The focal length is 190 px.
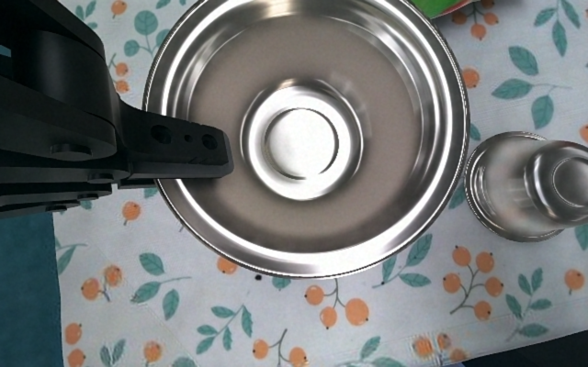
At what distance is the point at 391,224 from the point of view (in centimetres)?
7.3

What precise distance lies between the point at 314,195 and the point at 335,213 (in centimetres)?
2.2

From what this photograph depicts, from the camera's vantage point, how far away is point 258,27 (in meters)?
0.088

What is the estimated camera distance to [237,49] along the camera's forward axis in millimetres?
90

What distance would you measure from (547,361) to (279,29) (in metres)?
0.563

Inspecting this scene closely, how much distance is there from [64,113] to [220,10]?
0.081 m

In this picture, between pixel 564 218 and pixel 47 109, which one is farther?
pixel 564 218

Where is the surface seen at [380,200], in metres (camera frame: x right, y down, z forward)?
(0.039, 0.008, 0.084)

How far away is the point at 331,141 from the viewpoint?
11.8 centimetres

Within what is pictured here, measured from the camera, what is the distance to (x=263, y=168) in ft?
0.382

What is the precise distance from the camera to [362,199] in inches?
3.73

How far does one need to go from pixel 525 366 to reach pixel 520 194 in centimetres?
34.5

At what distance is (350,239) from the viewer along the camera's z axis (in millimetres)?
75

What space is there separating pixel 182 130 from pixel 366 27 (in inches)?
3.65

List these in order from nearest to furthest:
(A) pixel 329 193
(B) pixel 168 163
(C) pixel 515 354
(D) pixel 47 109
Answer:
(D) pixel 47 109
(B) pixel 168 163
(A) pixel 329 193
(C) pixel 515 354

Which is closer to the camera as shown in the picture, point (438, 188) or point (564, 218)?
point (438, 188)

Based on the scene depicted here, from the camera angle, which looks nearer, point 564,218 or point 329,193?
point 329,193

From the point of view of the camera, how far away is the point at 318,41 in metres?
0.098

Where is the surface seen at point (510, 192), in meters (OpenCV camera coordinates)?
(0.221, 0.009, 0.189)

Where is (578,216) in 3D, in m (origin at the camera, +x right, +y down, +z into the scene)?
(0.262, 0.031, 0.171)

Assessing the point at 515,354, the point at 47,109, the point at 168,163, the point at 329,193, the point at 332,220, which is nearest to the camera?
the point at 47,109

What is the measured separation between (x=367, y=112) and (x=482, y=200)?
0.680ft

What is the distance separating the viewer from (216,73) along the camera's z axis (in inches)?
3.54
